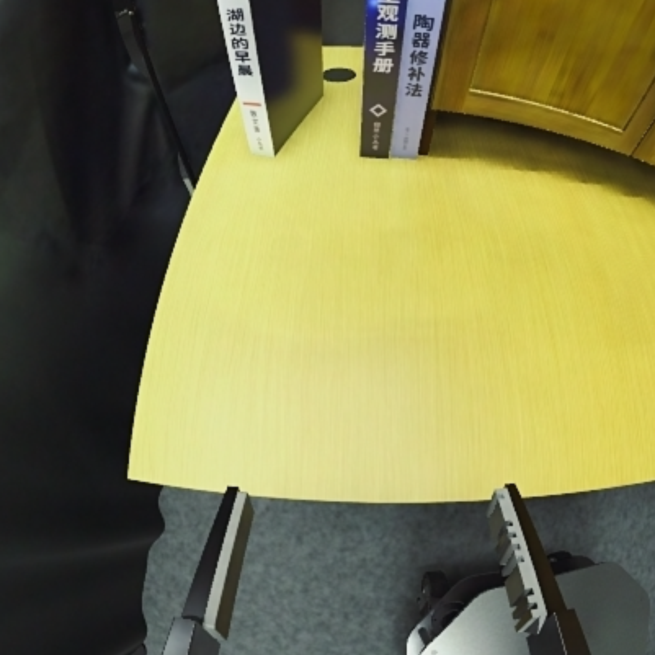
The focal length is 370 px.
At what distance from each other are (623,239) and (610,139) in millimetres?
138

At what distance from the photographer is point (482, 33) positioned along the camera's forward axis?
0.263 meters

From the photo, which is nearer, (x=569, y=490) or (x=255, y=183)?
(x=569, y=490)

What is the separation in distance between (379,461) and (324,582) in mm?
803

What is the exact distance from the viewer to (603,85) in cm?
27.5

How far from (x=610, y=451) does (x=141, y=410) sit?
1.512ft

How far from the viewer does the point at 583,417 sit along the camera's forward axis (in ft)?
0.958

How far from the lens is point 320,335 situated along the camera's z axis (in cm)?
34.2

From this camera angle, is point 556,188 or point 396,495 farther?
point 556,188

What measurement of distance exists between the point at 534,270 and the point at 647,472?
256 mm

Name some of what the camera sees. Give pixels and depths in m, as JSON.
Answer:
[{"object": "light grey book", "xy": [422, 18], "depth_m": 0.264}]

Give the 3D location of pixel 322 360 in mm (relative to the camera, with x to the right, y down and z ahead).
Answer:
(-4, 29, 332)

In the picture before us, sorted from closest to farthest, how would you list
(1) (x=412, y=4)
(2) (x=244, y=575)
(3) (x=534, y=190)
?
(1) (x=412, y=4) < (3) (x=534, y=190) < (2) (x=244, y=575)

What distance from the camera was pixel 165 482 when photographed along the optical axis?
29.2 centimetres

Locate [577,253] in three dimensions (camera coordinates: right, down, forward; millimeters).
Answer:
(297, -97, 371)

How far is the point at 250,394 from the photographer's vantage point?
322 mm

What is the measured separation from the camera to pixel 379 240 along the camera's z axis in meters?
0.384

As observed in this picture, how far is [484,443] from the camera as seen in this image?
29.1cm
